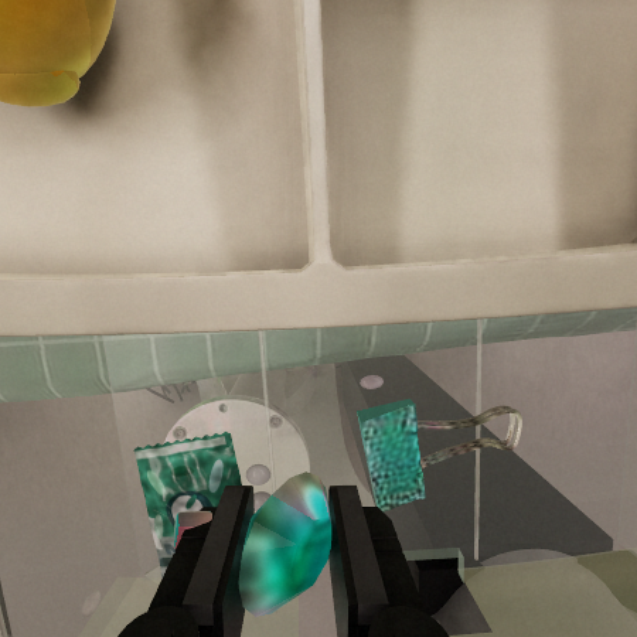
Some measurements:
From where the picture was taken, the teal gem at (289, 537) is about 0.079 meters away.
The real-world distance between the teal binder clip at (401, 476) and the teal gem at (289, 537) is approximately 0.064 meters.
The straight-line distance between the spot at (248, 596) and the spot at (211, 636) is 0.018 meters.
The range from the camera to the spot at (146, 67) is 0.063 meters.
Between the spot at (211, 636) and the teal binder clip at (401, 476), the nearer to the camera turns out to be the spot at (211, 636).
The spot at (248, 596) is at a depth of 0.076 meters.
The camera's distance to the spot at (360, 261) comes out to 0.069 meters.
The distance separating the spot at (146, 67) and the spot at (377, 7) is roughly 0.039 meters.
